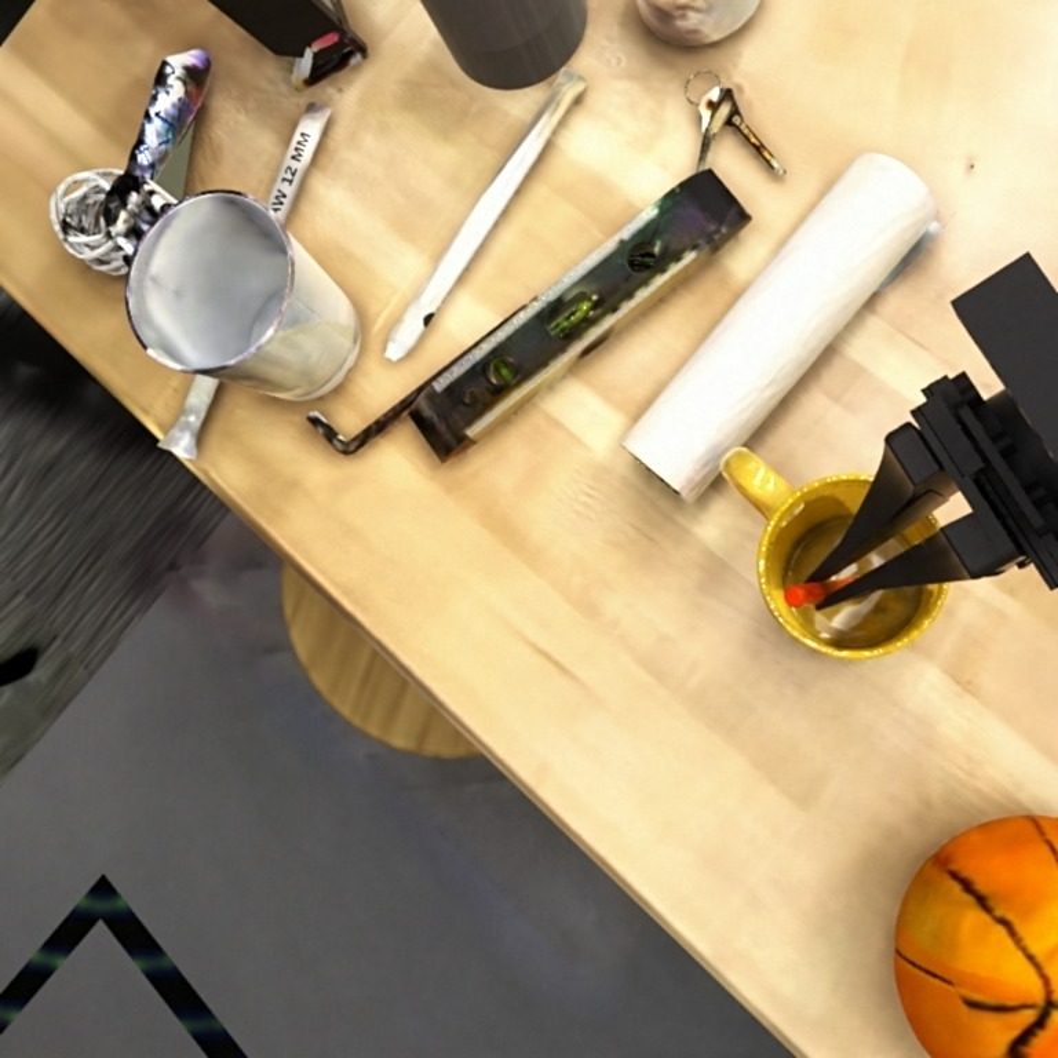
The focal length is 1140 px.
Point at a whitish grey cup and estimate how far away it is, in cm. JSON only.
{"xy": [199, 287], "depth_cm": 68.8}
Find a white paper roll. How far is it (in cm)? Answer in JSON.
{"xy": [857, 223], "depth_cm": 59.4}
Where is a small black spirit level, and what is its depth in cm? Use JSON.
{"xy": [690, 239], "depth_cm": 65.2}
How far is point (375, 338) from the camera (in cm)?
72.3
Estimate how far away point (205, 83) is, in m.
0.776
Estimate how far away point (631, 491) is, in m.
0.664
